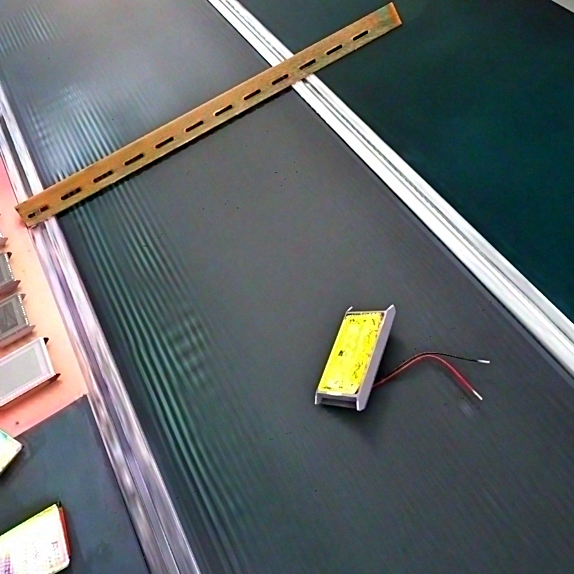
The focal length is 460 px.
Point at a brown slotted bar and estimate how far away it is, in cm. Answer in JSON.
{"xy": [373, 20], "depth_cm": 73.0}
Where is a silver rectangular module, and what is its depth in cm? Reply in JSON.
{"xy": [29, 360], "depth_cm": 53.0}
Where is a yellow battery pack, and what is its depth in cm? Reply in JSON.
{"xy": [362, 356], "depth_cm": 45.9}
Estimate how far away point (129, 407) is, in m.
0.50
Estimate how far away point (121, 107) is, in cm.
75.3
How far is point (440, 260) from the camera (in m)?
0.54
